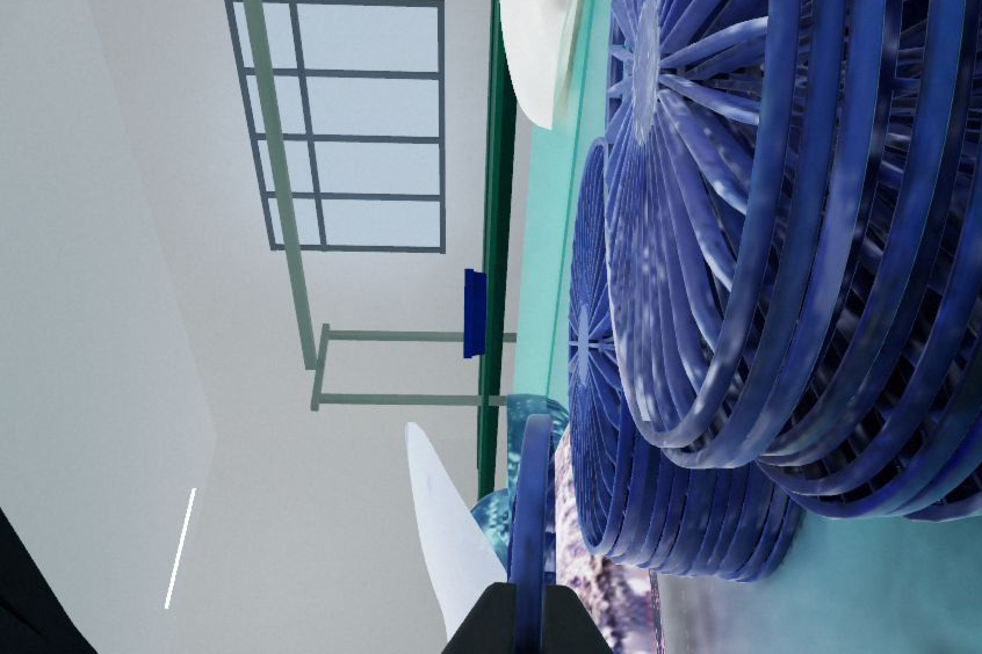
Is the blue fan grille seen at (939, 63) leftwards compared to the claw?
no
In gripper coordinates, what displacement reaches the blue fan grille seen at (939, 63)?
right by 46 mm, up by 60 mm, forward by 28 mm
